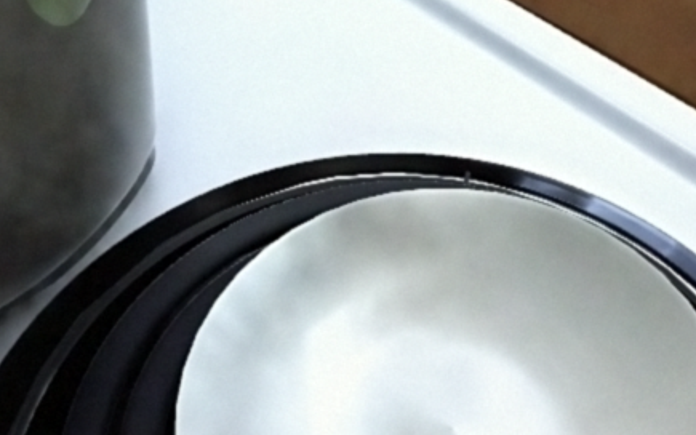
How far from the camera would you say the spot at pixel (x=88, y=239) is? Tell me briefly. Around 21.7 cm.
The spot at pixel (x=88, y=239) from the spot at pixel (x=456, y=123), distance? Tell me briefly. I get 11.1 cm.
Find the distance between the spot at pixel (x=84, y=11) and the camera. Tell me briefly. The spot at pixel (x=84, y=11) sits about 16.8 cm away.
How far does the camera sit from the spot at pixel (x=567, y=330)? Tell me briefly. Maybe 17.4 cm.
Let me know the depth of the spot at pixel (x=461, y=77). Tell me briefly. 26.5 cm.
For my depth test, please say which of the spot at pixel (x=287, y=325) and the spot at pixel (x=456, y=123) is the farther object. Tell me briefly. the spot at pixel (x=456, y=123)
